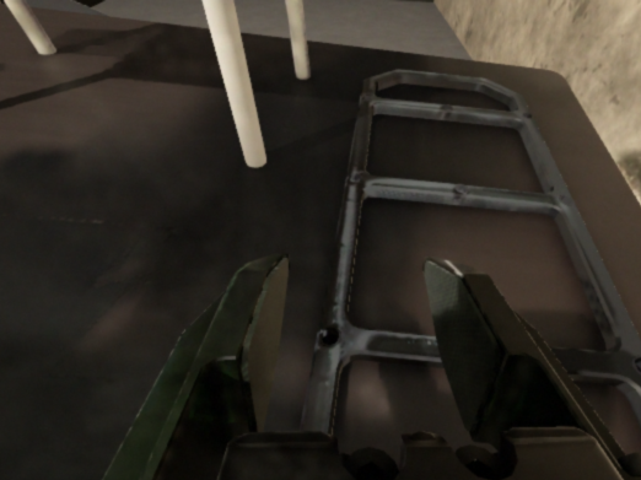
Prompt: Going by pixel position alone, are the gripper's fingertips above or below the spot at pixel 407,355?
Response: above

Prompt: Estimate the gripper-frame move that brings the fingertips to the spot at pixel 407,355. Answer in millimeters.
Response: 24 to the right, 69 down and 19 forward

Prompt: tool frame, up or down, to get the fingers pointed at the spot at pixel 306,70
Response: up

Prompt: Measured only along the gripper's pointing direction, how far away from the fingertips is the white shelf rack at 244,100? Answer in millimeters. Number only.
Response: 152

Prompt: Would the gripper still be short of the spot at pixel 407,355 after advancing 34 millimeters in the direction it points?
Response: no

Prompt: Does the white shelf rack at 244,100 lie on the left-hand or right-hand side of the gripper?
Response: left

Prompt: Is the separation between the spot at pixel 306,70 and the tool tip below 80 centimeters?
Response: yes

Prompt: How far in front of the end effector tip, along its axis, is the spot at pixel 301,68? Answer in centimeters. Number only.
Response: 31.6

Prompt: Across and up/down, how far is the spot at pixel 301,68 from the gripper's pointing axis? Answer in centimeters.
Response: 4.8 to the left and 5.4 up

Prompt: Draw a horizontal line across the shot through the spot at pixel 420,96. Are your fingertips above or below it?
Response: below

